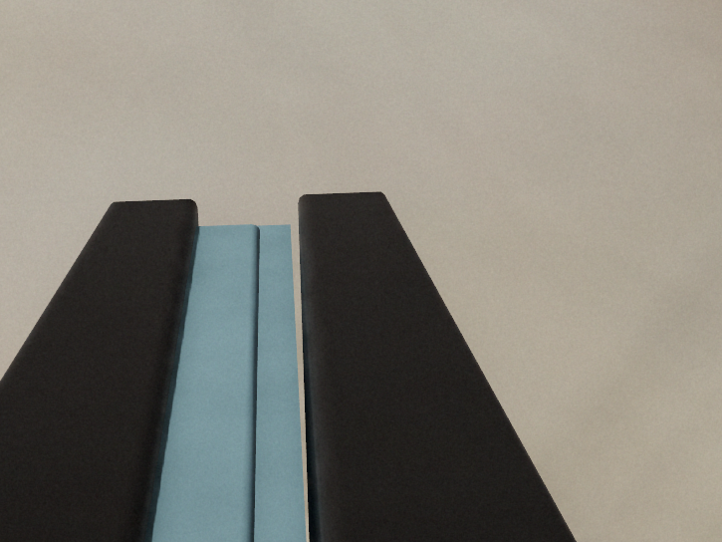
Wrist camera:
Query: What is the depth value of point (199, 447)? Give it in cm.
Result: approximately 4.3 centimetres
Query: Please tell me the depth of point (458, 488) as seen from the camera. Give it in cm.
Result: approximately 3.8 centimetres
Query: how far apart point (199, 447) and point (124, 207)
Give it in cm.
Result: approximately 2.4 centimetres
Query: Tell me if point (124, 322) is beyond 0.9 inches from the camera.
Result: yes
